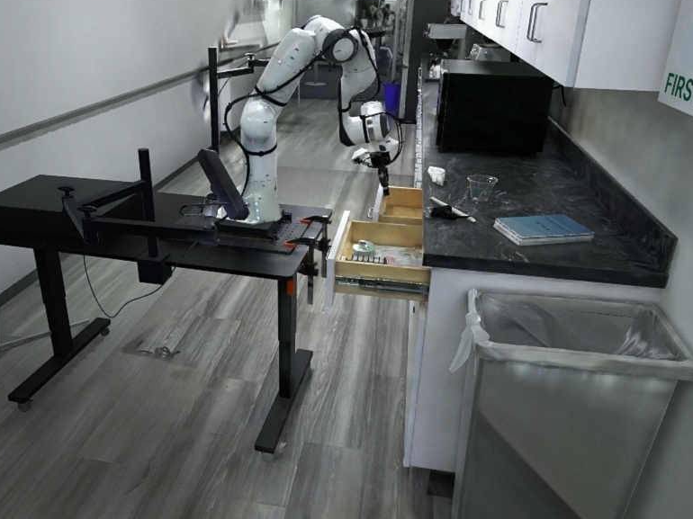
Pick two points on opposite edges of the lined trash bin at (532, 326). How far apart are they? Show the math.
True span ≈ 50.3 cm
Edge pixels: (464, 330), (656, 321)
Span in pixels = √((656 - 464)² + (330 - 321)²) = 192 px
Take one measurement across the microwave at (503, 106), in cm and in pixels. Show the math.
True span ≈ 46.7 cm
Edge pixels: (437, 102), (549, 110)
Span in pixels = √((549 - 437)² + (110 - 102)²) = 112 px
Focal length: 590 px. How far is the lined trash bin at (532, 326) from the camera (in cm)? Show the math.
Depth = focal length × true span / span in pixels = 590 × 50.3 / 192 = 154.6 cm
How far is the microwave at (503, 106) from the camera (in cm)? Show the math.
Depth = focal length × true span / span in pixels = 590 × 46.7 / 112 = 246.0 cm
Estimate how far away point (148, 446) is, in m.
2.089
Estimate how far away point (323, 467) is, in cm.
201.5
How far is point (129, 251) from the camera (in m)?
1.853
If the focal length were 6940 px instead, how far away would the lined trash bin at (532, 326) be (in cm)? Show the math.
Depth = focal length × true span / span in pixels = 6940 × 50.3 / 192 = 1818.1 cm
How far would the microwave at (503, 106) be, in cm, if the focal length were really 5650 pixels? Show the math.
Depth = focal length × true span / span in pixels = 5650 × 46.7 / 112 = 2355.8 cm
